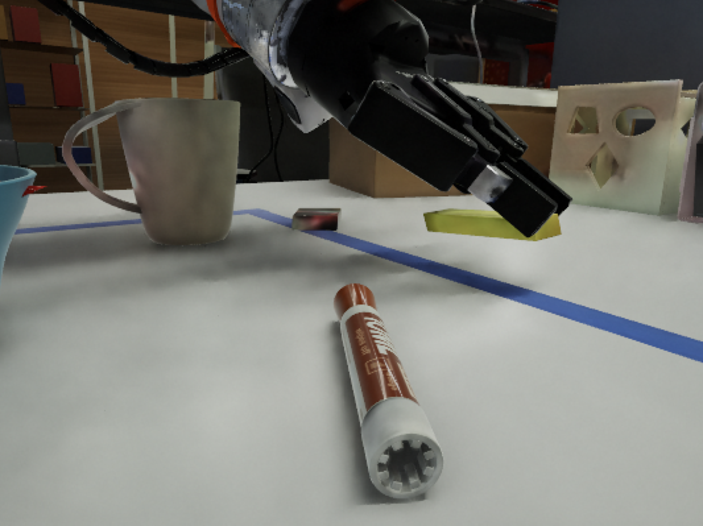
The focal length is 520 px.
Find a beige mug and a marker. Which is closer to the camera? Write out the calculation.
Beige mug: pixel (168, 145), depth ≈ 34.2 cm
Marker: pixel (385, 389), depth ≈ 13.9 cm
Comparison: 13.9 < 34.2
Closer to the camera: marker
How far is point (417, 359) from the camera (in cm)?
19.9
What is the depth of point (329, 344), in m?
0.210
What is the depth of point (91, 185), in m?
0.351
